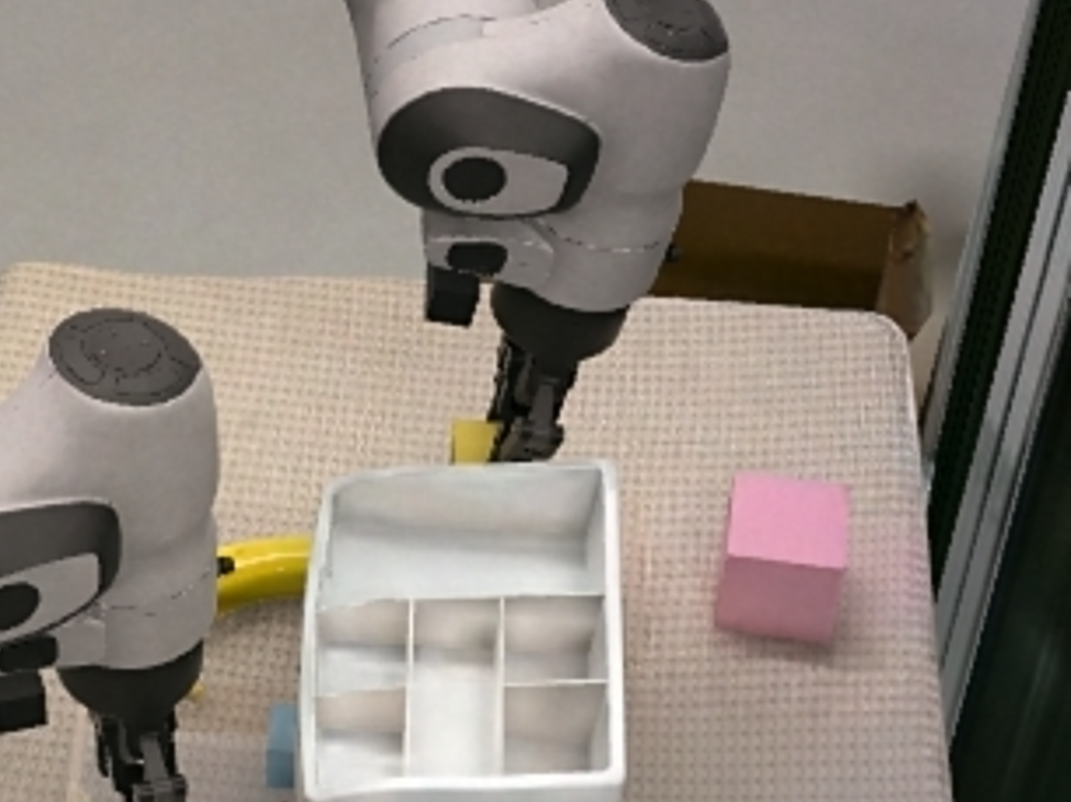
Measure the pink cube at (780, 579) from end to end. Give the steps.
True size ≈ 9.6 cm
Edge pixels: (773, 636), (793, 476)
Size in the image = √((793 - 773)² + (636 - 476)²) = 161 px
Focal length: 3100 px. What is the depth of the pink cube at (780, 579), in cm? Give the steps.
Distance = focal length · true size / size in the image = 3100 · 9.6 / 161 = 184.8 cm
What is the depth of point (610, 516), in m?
1.596
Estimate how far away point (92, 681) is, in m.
1.523
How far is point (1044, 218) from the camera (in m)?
1.880
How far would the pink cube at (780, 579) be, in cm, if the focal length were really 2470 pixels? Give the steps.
Distance = focal length · true size / size in the image = 2470 · 9.6 / 161 = 147.3 cm
